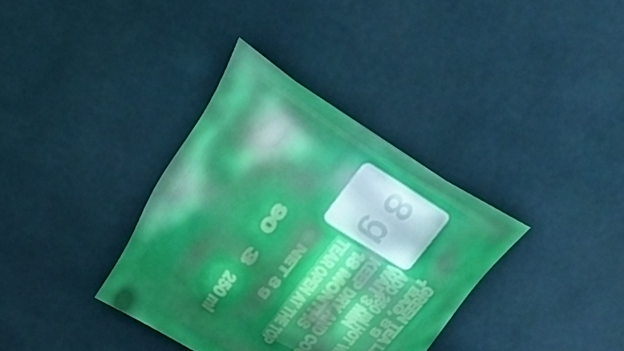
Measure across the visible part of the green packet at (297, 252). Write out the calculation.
Actual size ≈ 9.7 cm
Endpoints: (166, 167), (433, 341)
Size in the image = √((433 - 166)² + (341 - 167)²) = 319 px
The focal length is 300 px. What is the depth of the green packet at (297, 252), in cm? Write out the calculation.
Depth = focal length × actual size / size in the image = 300 × 9.7 / 319 = 9.1 cm
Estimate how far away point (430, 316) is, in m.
0.093
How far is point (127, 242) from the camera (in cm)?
9.6
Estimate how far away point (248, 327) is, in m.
0.091
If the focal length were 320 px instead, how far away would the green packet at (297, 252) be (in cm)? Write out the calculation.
Depth = focal length × actual size / size in the image = 320 × 9.7 / 319 = 9.7 cm
